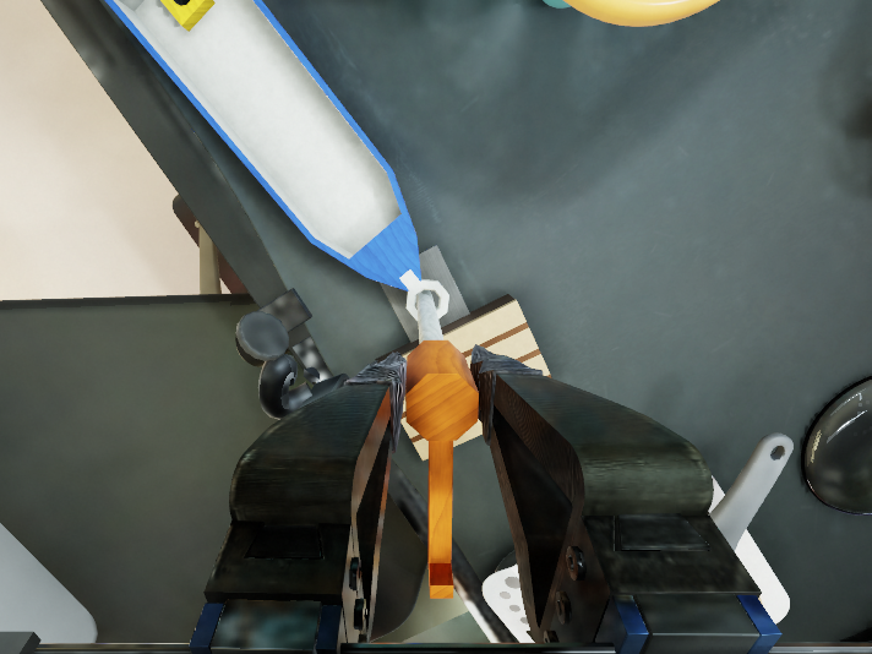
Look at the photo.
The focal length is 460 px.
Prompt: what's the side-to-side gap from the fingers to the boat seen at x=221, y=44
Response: left by 118 mm

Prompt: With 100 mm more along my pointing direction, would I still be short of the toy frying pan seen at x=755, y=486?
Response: no

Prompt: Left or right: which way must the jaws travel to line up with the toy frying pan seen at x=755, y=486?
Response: right

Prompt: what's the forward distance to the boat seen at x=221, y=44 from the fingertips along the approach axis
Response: 191 mm

